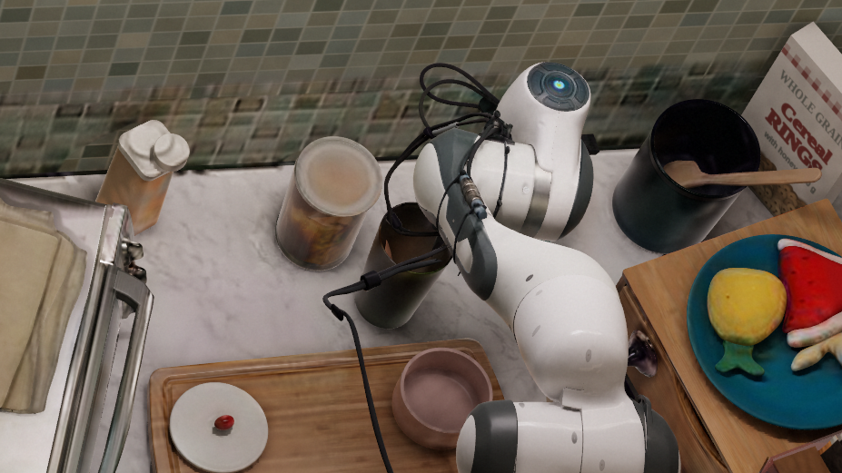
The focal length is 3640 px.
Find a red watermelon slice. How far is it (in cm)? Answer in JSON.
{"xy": [834, 298], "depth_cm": 423.6}
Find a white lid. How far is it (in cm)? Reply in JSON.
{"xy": [229, 434], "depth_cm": 411.6}
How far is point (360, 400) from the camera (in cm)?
419.0
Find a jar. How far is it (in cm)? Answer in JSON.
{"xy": [321, 243], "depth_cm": 422.7}
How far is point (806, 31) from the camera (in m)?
4.28
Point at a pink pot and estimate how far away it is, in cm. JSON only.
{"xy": [432, 416], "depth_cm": 419.7}
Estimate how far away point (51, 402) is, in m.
3.88
